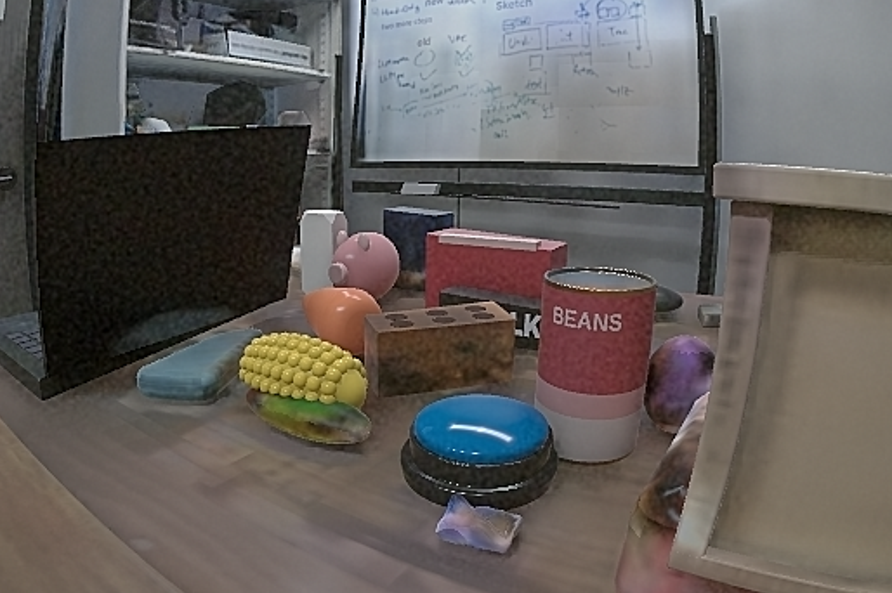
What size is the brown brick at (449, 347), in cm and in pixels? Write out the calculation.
True span ~ 11.4 cm
Edge pixels: (364, 357), (513, 341)
Span in the image = sqrt((513 - 364)**2 + (357 - 341)**2) = 150 px
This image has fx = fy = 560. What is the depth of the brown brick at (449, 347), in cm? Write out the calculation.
Distance from the camera = focal length * true span / span in the image = 560 * 11.4 / 150 = 42.6 cm
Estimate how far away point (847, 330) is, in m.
0.093
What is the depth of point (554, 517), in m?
0.238
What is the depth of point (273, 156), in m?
0.508
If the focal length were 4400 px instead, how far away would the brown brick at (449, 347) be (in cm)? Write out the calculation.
Distance from the camera = focal length * true span / span in the image = 4400 * 11.4 / 150 = 334.4 cm
